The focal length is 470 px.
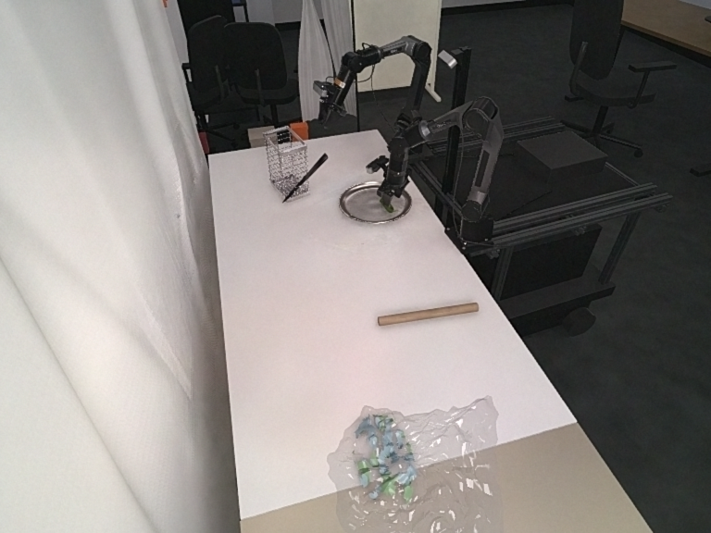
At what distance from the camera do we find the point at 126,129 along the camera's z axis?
1.083 meters

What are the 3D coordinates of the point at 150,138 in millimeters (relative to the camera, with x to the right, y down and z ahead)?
(-559, -349, 1290)

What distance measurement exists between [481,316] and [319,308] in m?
0.449

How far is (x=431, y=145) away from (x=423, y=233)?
2.024 feet

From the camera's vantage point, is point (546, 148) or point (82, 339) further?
point (546, 148)

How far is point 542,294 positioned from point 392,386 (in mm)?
1168

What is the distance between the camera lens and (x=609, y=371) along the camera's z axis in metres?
2.038

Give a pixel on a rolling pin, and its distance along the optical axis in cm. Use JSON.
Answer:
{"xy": [428, 313], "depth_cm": 127.8}

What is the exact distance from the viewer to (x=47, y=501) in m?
0.485

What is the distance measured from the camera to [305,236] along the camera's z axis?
1.578 meters

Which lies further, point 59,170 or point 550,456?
point 550,456

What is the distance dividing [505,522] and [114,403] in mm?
747

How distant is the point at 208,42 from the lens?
3.096 meters

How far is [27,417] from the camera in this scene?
0.476 metres

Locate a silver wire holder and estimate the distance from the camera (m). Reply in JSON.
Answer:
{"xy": [288, 182], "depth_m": 1.823}

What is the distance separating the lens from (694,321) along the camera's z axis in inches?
87.83

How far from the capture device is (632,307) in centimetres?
230.5

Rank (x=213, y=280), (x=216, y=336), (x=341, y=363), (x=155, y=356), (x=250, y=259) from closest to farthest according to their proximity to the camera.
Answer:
1. (x=155, y=356)
2. (x=341, y=363)
3. (x=250, y=259)
4. (x=216, y=336)
5. (x=213, y=280)

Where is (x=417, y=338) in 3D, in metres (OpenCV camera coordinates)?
(0.165, 0.189, 1.248)
